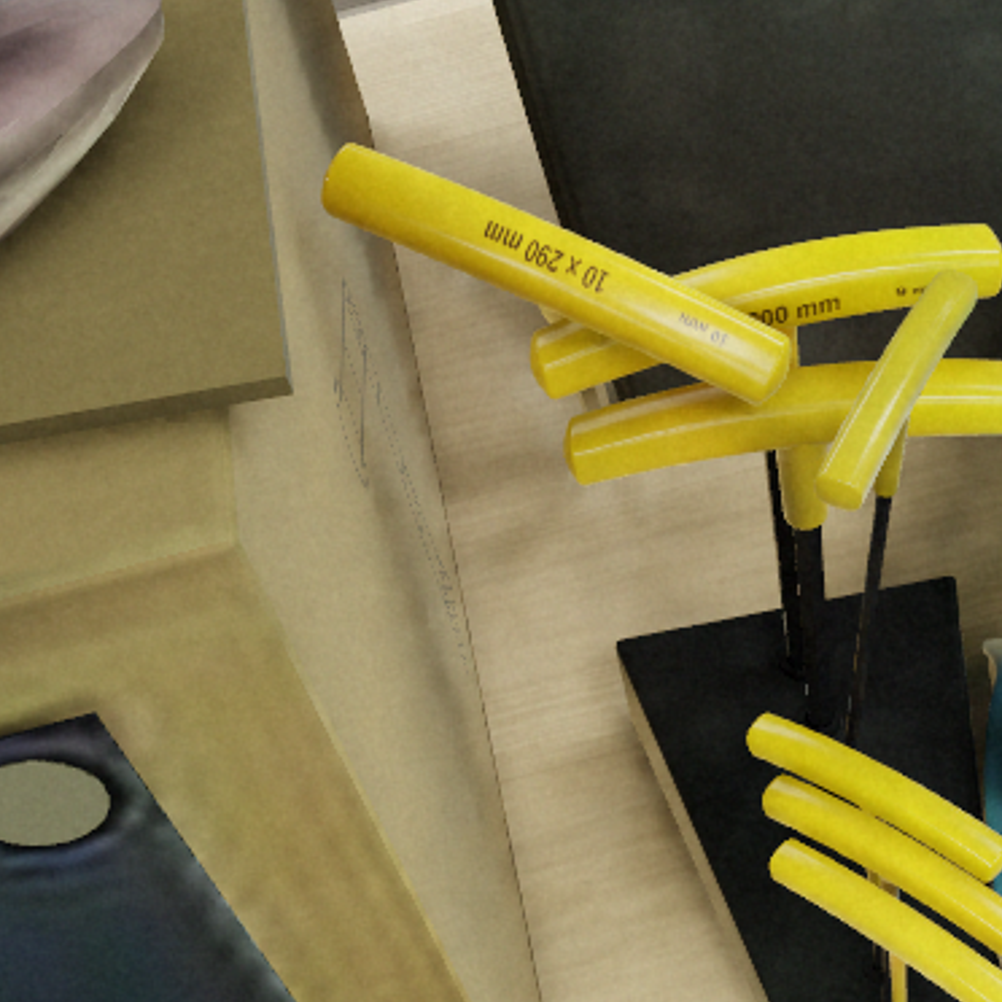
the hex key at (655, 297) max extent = 12.9 cm
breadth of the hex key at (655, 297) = 2.0 cm
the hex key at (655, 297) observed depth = 40.5 cm
